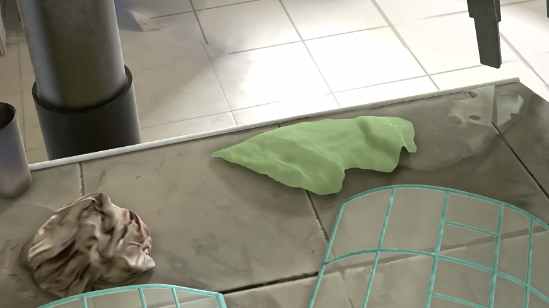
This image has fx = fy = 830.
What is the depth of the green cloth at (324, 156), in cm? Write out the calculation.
Physical size ≈ 21.1 cm
Opposite edges: (245, 166), (415, 145)
Size in the image = √((415 − 245)² + (166 − 145)²) = 171 px
Distance from the camera = focal length × physical size ÷ size in the image = 830 × 21.1 ÷ 171 = 102.4 cm
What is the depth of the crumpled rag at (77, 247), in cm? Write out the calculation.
Physical size ≈ 13.6 cm
Opposite edges: (26, 270), (141, 221)
Size in the image = √((141 − 26)² + (270 − 221)²) = 125 px
Distance from the camera = focal length × physical size ÷ size in the image = 830 × 13.6 ÷ 125 = 90.3 cm
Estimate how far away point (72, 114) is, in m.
1.25
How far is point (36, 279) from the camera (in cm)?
89.9
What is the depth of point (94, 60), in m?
1.22
